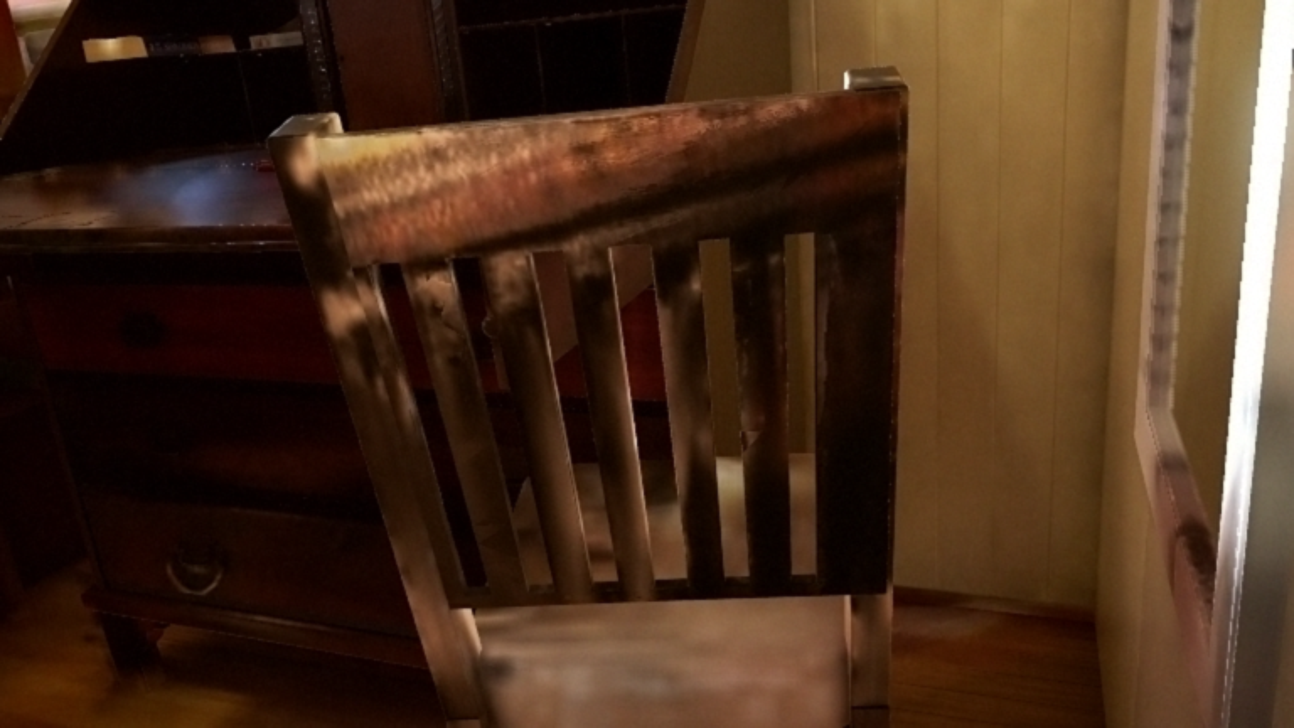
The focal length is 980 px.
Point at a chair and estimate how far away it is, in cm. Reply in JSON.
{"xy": [636, 622], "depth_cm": 74.9}
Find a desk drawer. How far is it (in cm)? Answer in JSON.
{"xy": [159, 435], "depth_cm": 136.9}
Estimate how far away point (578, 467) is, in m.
1.040
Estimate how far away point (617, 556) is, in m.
0.633
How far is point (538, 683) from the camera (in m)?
0.704
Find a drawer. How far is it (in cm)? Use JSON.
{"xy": [260, 535], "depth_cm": 136.2}
